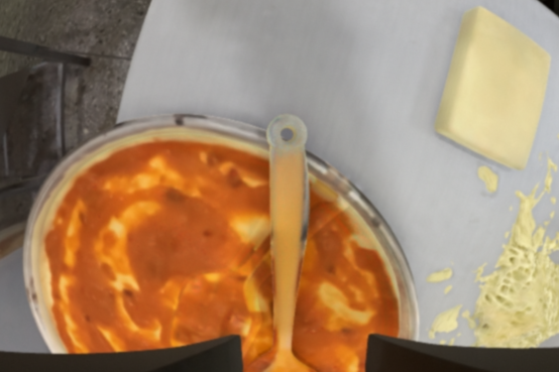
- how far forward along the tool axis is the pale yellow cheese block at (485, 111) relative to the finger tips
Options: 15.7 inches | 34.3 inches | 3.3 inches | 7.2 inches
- 3.3 inches
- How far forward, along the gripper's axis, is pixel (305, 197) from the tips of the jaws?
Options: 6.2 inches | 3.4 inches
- 3.4 inches
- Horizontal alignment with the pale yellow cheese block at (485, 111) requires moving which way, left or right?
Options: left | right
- right
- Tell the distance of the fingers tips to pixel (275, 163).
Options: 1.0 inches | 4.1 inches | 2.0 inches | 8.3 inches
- 4.1 inches
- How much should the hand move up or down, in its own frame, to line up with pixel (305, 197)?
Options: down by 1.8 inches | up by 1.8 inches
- up by 1.8 inches
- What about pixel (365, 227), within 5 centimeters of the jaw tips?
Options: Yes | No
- No
